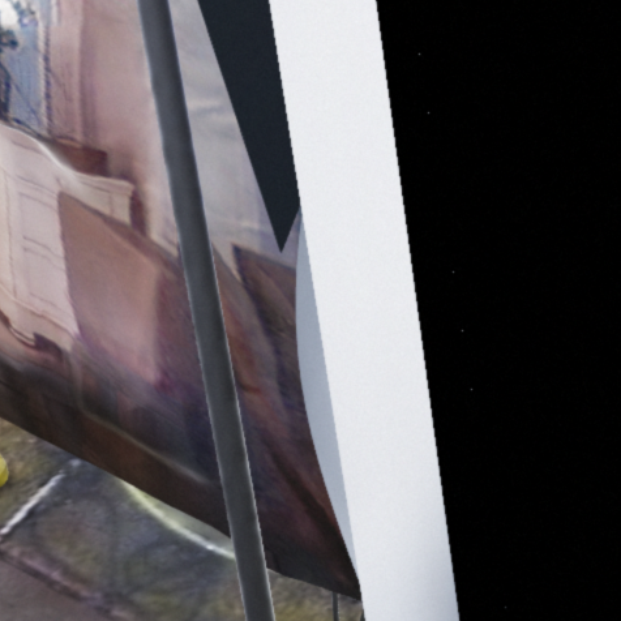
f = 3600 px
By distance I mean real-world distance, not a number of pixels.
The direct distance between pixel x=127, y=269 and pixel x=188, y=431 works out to 16 centimeters.
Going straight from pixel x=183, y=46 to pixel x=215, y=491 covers 50 centimeters.
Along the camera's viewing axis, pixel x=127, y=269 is 324 centimeters out.
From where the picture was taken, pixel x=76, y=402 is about 343 centimeters away.
